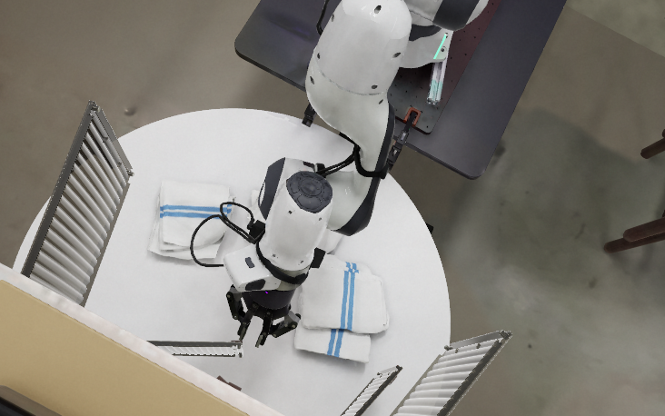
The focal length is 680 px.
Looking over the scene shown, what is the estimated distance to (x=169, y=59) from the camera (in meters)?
2.365

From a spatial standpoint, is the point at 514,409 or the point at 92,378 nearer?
the point at 92,378

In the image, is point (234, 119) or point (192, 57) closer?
point (234, 119)

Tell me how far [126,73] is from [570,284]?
166.2 cm

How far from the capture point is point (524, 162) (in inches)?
94.57

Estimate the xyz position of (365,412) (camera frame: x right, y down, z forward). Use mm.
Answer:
(68, 421, 1386)

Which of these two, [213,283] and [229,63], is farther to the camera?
[229,63]

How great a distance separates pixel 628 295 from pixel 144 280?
166.6 centimetres

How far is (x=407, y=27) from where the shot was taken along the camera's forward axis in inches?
32.94

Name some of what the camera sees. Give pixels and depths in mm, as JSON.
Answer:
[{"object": "white towel", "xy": [337, 296], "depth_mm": 1401}, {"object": "cabinet tier", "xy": [105, 173], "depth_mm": 779}, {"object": "white stacked cabinet", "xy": [353, 408], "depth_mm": 1255}]

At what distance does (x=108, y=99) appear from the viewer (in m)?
2.301

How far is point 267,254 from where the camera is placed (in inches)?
40.31

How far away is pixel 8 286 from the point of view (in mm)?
498

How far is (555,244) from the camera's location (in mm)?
2327

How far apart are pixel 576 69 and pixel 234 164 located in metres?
1.577

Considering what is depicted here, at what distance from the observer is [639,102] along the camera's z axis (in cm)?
252.2

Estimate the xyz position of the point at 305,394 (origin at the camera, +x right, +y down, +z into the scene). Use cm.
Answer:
(-5.5, 38.2, 138.3)

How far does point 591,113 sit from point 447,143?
4.090 ft
